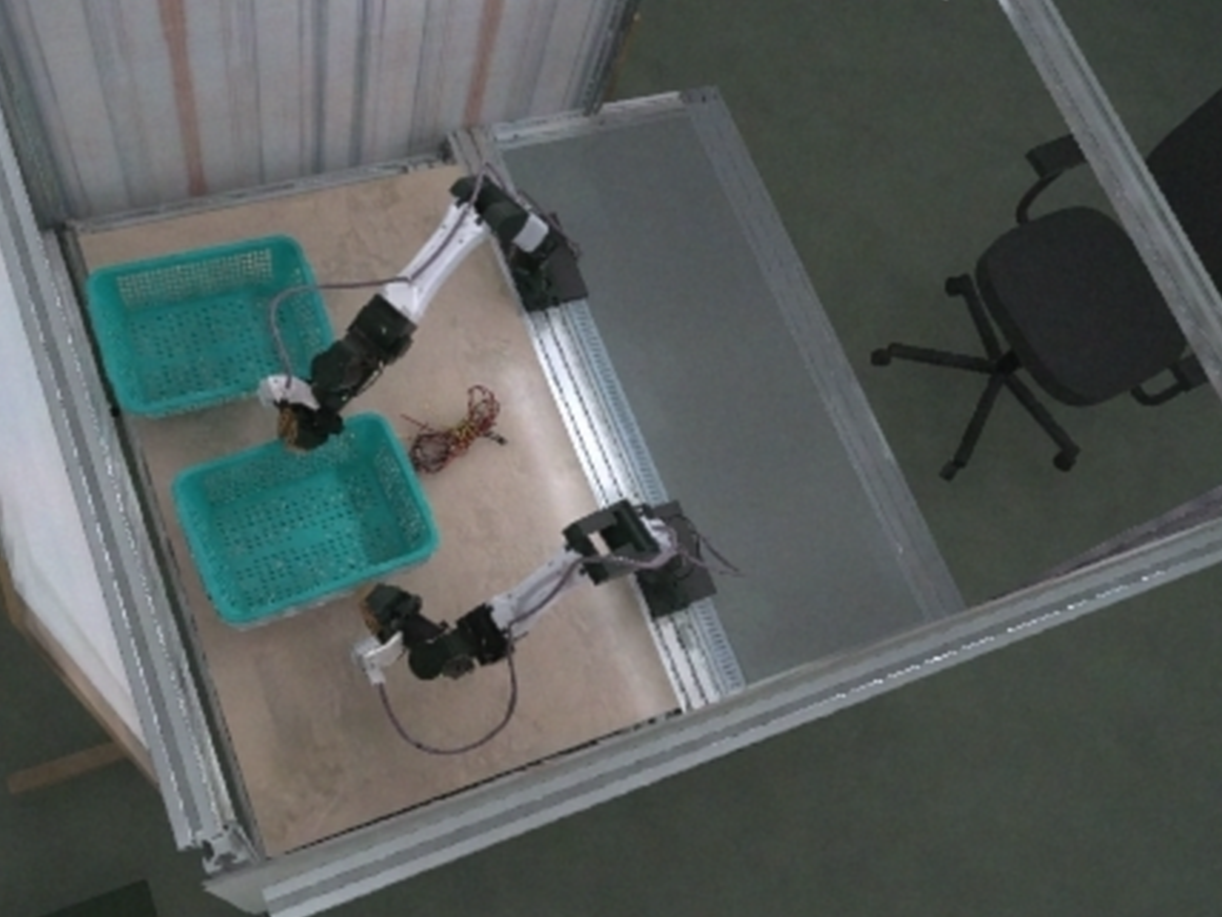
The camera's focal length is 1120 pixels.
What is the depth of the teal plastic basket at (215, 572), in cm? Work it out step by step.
True span ~ 36.0 cm
Opposite edges: (191, 554), (414, 474)
Apparent span = sqrt((414 - 191)**2 + (554 - 474)**2) = 237 px
Distance = focal length * true span / apparent span = 1120 * 36.0 / 237 = 170.1 cm
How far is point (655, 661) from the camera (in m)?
1.907
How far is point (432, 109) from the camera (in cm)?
207.4
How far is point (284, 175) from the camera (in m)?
2.093
